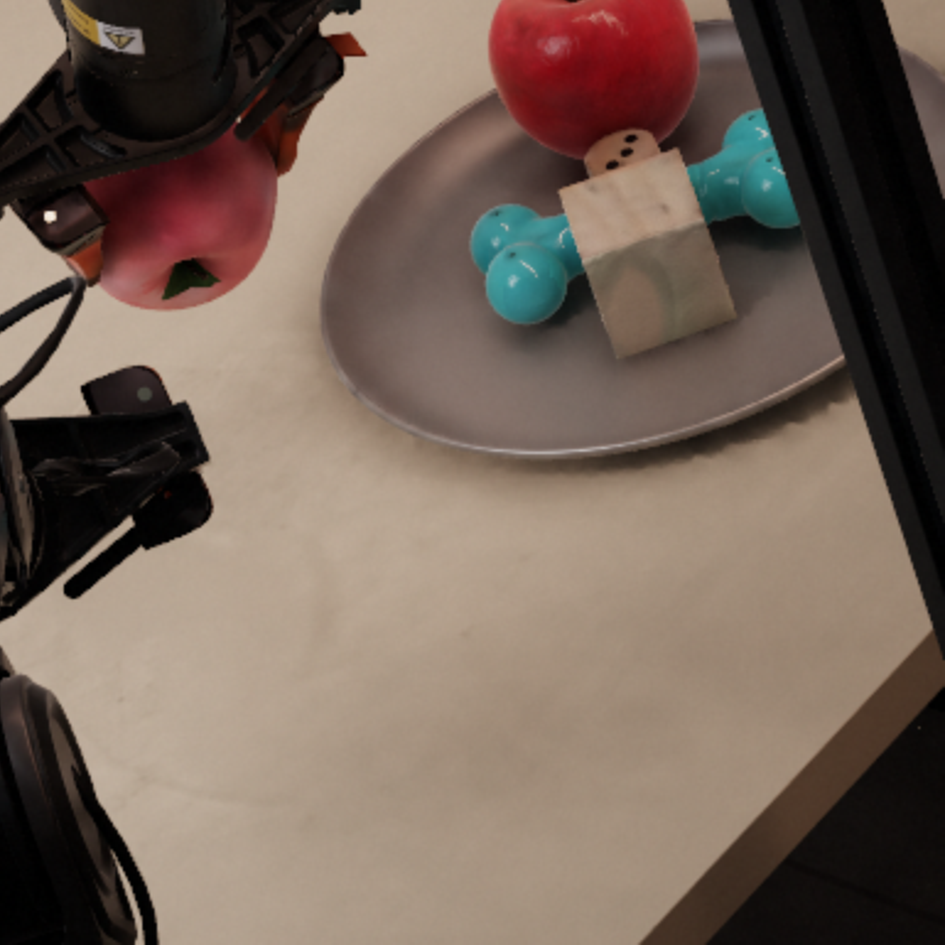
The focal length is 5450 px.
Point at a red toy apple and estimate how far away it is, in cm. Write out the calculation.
Pixel: (558, 50)
Endpoints: (491, 75), (694, 30)
Size in pixels = √((694 − 491)² + (75 − 30)²) = 208 px
Physical size ≈ 8.0 cm
Distance from the camera = focal length × physical size / size in pixels = 5450 × 8.0 / 208 = 209.6 cm
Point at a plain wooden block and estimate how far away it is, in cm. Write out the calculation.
Pixel: (661, 234)
Endpoints: (618, 169), (677, 338)
Size in pixels = √((677 − 618)² + (338 − 169)²) = 179 px
Physical size ≈ 6.7 cm
Distance from the camera = focal length × physical size / size in pixels = 5450 × 6.7 / 179 = 204.0 cm
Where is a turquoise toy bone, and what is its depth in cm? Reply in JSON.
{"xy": [533, 278], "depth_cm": 205.2}
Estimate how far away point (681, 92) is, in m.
2.11
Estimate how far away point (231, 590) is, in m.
2.01
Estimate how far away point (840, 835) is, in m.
2.91
